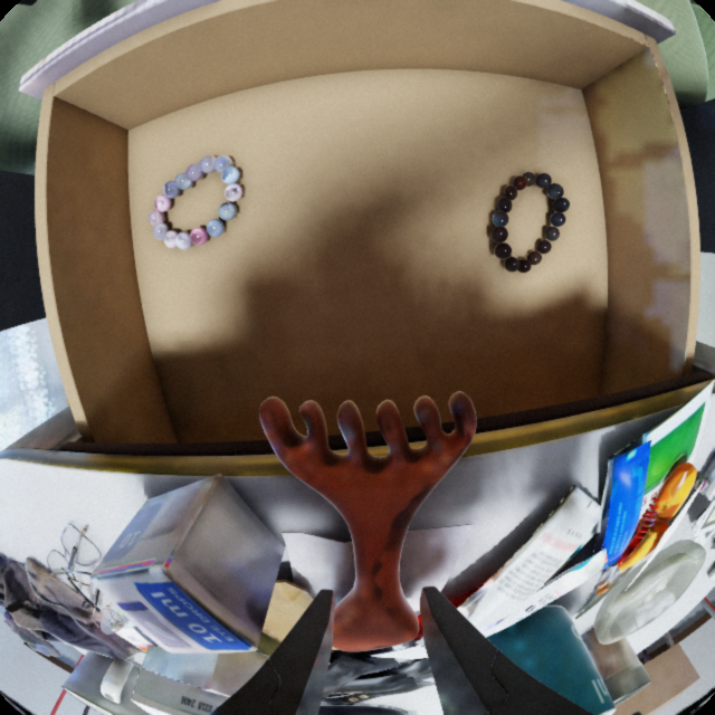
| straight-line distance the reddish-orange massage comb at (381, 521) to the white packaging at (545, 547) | 8.4 cm |
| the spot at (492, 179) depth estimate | 21.3 cm |
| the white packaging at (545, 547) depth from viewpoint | 12.0 cm |
